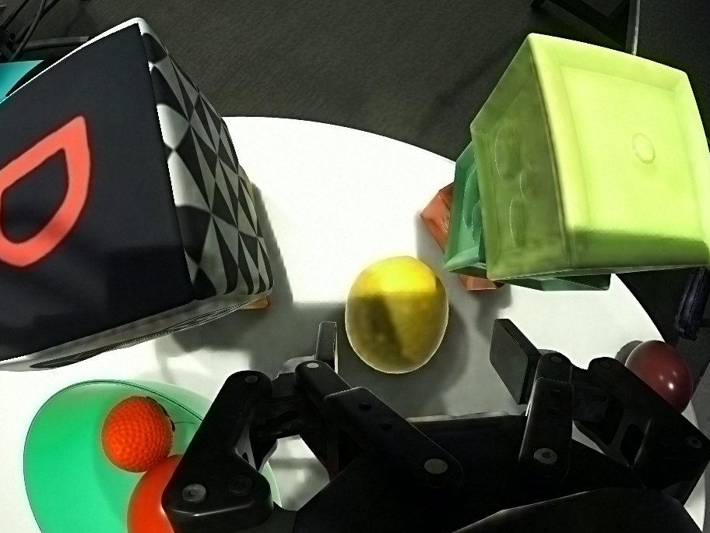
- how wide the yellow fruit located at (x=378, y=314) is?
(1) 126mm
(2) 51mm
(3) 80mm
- 2
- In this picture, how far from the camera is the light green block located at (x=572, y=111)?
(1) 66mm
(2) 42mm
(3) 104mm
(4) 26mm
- 1
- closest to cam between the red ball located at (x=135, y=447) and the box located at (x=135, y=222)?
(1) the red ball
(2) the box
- 2
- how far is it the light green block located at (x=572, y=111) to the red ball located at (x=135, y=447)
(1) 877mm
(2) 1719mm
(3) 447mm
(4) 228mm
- 4
